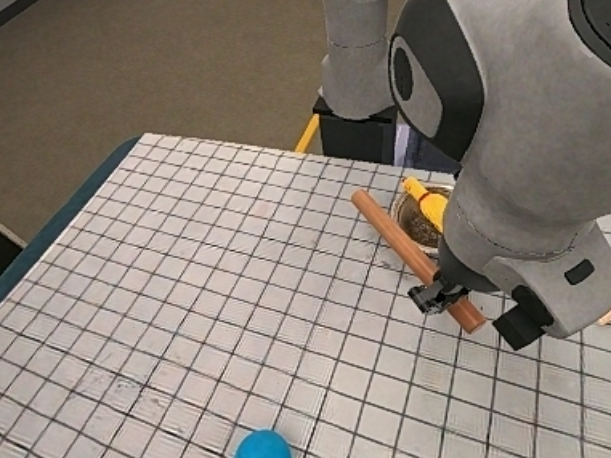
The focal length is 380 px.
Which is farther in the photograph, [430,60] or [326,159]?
[326,159]

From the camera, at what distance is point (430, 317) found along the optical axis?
50.7cm

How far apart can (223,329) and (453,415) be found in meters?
0.321

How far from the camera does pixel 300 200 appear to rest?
0.669m

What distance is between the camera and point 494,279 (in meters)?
0.261

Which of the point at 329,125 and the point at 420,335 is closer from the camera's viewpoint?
the point at 420,335

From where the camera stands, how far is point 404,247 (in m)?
0.467

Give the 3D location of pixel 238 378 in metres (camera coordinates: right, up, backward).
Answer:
(-0.087, -0.200, -0.497)

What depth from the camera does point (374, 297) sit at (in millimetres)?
538

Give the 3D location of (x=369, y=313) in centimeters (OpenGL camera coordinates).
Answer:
(9.2, -12.0, -52.4)

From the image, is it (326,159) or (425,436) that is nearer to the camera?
(425,436)

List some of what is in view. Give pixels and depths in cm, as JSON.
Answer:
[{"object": "yellow rubber chicken", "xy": [435, 215], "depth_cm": 52.4}, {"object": "wooden rod", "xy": [368, 208], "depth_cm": 51.2}]

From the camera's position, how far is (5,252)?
1.280 meters

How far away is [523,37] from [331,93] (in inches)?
25.30

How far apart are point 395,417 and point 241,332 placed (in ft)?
0.766

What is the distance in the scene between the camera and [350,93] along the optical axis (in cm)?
74.1

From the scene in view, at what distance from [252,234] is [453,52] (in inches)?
18.94

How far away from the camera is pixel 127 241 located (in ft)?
2.203
